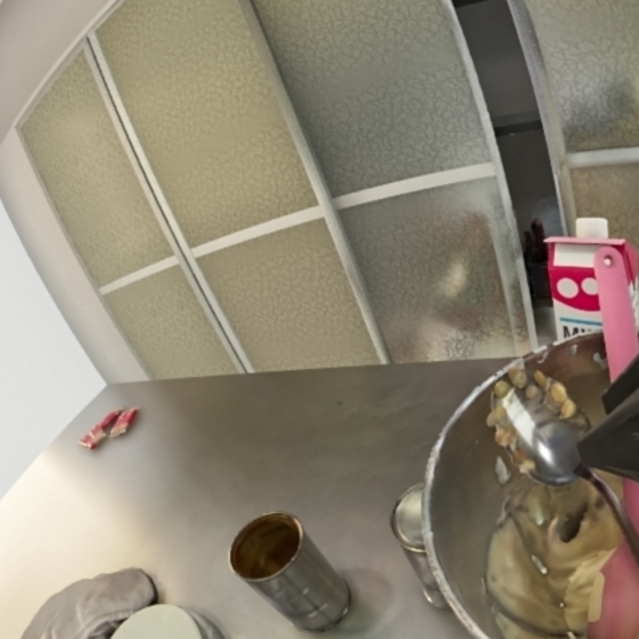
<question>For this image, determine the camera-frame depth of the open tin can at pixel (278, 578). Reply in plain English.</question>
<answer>The camera is 0.277 meters from the open tin can at pixel (278, 578).</answer>
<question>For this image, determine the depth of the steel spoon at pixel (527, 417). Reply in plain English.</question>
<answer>The camera is 0.188 meters from the steel spoon at pixel (527, 417).</answer>
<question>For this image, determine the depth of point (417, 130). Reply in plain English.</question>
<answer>The camera is 1.189 meters from point (417, 130).</answer>
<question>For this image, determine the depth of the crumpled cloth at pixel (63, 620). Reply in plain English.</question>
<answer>The camera is 0.389 meters from the crumpled cloth at pixel (63, 620).</answer>
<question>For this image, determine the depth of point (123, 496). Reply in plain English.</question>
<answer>The camera is 0.630 meters from point (123, 496).</answer>
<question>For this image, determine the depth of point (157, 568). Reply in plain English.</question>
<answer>The camera is 0.459 meters from point (157, 568).</answer>
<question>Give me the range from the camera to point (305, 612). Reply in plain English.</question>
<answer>It's roughly 0.298 meters from the lens.</answer>
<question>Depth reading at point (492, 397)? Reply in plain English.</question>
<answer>It's 0.183 meters away.</answer>
